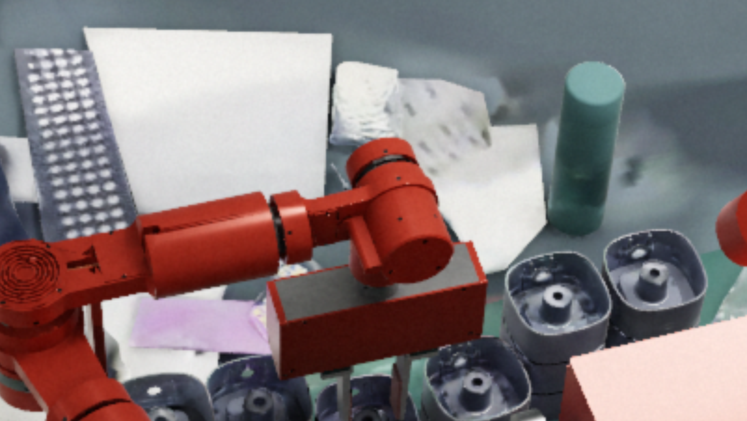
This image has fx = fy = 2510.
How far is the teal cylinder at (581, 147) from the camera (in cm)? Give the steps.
Actual span ~ 5.3 cm
Edge pixels: (555, 144), (614, 152)
Span in pixels = sqrt((614 - 555)**2 + (152 - 144)**2) = 60 px
Depth = focal length * actual span / span in pixels = 2510 * 5.3 / 60 = 221.7 cm
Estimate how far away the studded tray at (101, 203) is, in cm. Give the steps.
Actual span ~ 7.9 cm
Edge pixels: (28, 146), (114, 132)
Span in pixels = sqrt((114 - 28)**2 + (146 - 132)**2) = 87 px
Depth = focal length * actual span / span in pixels = 2510 * 7.9 / 87 = 227.9 cm
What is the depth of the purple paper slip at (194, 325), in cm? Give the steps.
Actual span ~ 10.1 cm
Edge pixels: (134, 324), (251, 327)
Span in pixels = sqrt((251 - 134)**2 + (327 - 324)**2) = 117 px
Depth = focal length * actual span / span in pixels = 2510 * 10.1 / 117 = 216.7 cm
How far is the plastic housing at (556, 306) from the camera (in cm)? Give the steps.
Actual span ~ 9.7 cm
Edge pixels: (556, 251), (556, 362)
Span in pixels = 362 - 251 = 111 px
Depth = focal length * actual span / span in pixels = 2510 * 9.7 / 111 = 219.3 cm
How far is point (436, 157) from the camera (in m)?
2.332
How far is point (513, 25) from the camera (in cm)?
246.1
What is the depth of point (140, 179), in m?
2.293
